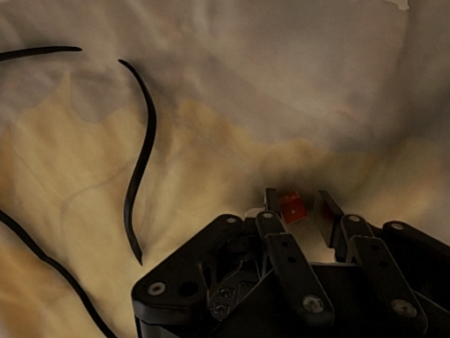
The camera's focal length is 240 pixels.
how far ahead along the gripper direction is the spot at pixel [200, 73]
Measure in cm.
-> 1.4 cm
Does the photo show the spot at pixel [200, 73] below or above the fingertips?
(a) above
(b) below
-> (a) above
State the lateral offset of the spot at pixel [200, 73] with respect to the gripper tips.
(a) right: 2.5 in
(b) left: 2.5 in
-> (b) left: 2.5 in
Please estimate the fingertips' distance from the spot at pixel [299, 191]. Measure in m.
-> 0.011 m
